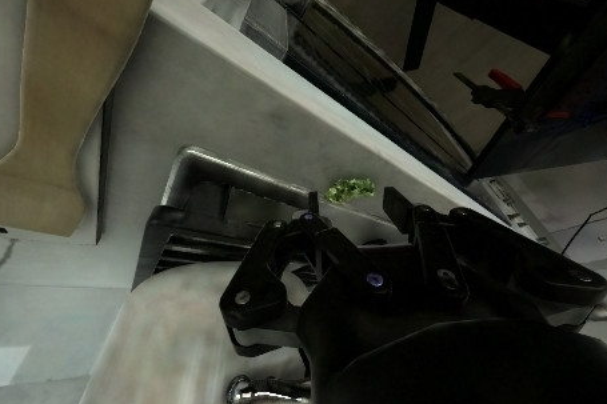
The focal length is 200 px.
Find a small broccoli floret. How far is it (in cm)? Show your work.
Position in the image: (335, 194)
Edges: (324, 194), (374, 184)
Size in pixels = sqrt((374 - 324)^2 + (194 - 184)^2) = 51 px
True size ≈ 4.5 cm
Depth = focal length * true size / size in pixels = 200 * 4.5 / 51 = 17.6 cm
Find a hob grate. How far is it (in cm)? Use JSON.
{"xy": [204, 220], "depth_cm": 15.2}
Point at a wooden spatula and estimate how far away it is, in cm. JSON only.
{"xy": [92, 27], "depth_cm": 7.2}
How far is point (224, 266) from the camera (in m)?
0.183
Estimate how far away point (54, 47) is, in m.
0.077
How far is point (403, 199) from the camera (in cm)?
13.9
